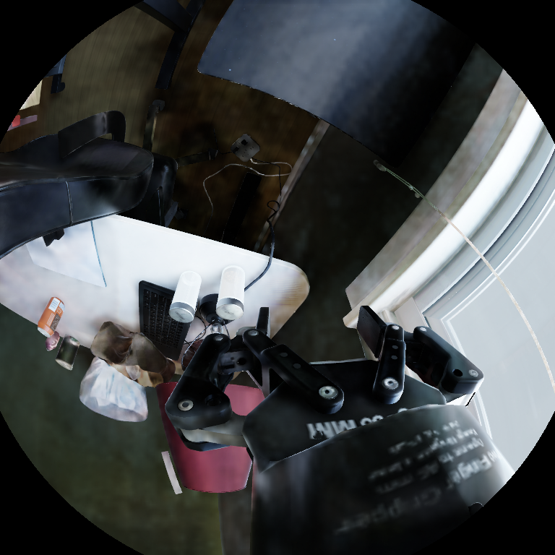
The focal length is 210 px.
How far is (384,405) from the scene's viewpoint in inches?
2.41

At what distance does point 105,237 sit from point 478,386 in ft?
1.634

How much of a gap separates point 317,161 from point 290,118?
0.272 meters

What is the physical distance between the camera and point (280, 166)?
918mm

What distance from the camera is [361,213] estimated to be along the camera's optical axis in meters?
0.420

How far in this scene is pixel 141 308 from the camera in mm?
433

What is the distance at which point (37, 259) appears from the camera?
0.292m

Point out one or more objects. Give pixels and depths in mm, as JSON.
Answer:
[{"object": "black chair", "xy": [89, 190], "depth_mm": 161}, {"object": "tin", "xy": [69, 346], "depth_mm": 554}, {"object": "brown bag", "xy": [144, 363], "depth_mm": 426}]

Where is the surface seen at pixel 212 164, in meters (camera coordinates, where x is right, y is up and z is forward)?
(-0.312, 0.539, 0.880)

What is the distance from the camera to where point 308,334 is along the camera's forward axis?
502 millimetres

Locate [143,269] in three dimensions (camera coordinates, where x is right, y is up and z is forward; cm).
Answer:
(-26.9, 1.5, 36.7)

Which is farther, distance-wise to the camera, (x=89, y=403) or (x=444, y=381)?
(x=89, y=403)

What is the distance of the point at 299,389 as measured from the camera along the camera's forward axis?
2.74 inches

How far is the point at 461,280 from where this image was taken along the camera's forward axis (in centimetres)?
21.7

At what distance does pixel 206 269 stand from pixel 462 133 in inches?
20.24

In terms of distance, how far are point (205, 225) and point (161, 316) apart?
786mm

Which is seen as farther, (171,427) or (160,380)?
(160,380)

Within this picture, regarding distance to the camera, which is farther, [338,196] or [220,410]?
[338,196]
